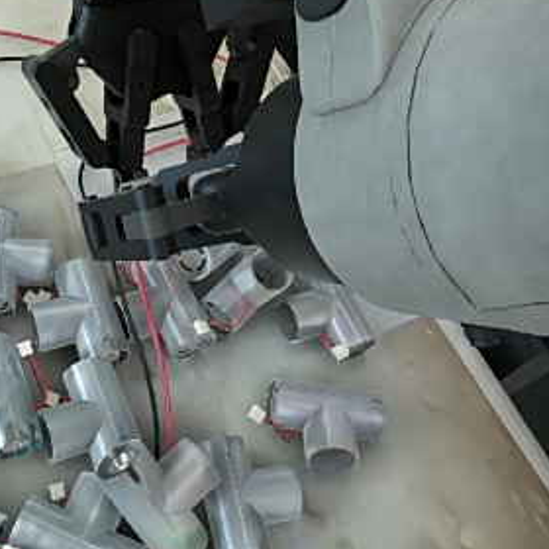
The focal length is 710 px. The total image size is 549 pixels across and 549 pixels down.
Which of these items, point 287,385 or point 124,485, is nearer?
point 124,485

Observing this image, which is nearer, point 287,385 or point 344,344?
point 287,385

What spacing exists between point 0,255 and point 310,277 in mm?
292

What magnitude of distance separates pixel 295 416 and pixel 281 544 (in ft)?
0.259

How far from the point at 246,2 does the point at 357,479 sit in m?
0.371

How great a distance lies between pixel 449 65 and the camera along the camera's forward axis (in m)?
0.148

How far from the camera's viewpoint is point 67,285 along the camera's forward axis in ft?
1.529

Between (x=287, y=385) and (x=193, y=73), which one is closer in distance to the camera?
(x=193, y=73)

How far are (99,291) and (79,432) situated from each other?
9.9 cm

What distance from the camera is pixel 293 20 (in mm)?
832

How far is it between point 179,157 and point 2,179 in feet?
0.475

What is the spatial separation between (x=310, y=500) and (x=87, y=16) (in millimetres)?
325

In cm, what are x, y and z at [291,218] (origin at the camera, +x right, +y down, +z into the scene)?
(0.4, -1.7, 21.4)

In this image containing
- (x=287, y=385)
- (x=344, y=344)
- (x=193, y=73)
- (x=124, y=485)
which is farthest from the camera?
(x=344, y=344)

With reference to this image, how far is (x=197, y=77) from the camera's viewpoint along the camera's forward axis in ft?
1.152

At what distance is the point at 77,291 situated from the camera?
0.462 meters

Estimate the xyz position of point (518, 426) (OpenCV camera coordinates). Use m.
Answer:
(0.173, 0.110, 0.544)

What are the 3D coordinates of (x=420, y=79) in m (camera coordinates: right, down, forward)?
(0.029, -0.041, 0.153)

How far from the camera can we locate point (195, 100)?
0.361 m

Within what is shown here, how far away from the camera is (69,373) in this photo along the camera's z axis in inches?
17.23

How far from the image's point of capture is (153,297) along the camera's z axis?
0.475 metres

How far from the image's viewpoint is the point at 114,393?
0.435 metres

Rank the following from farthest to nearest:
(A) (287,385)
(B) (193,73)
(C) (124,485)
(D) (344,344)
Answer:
(D) (344,344) > (A) (287,385) > (C) (124,485) > (B) (193,73)
